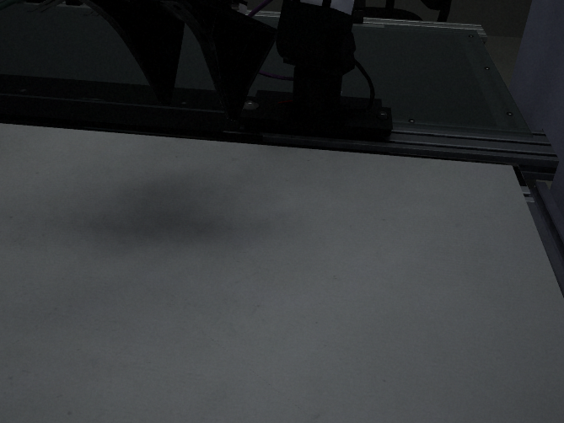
Query: From this vantage point, how far off is the spot at (362,189) (centimeters)? Answer in a sentence.
Result: The spot at (362,189) sits about 63.8 cm away.
Query: From this vantage point, how far off is the spot at (41,255) (centimeters)? Answer in a sentence.
Result: The spot at (41,255) sits about 52.3 cm away.
Query: From this vantage point, how far off is the spot at (303,4) (centimeters)? Answer in a sentence.
Result: The spot at (303,4) sits about 65.9 cm away.
Query: From this vantage point, how far off is the spot at (274,313) (centimeters)? Answer in a sentence.
Result: The spot at (274,313) sits about 47.1 cm away.
Query: From this vantage point, how far off is the spot at (72,328) (centimeters)? Answer in a sentence.
Result: The spot at (72,328) sits about 45.0 cm away.
Query: From this vantage point, how far off is the spot at (73,234) (centimeters)? Answer in a sentence.
Result: The spot at (73,234) sits about 55.1 cm away.
Query: Report the depth value at the spot at (39,393). [centimeters] Answer in a sentence.
Result: It's 39.9 cm away.
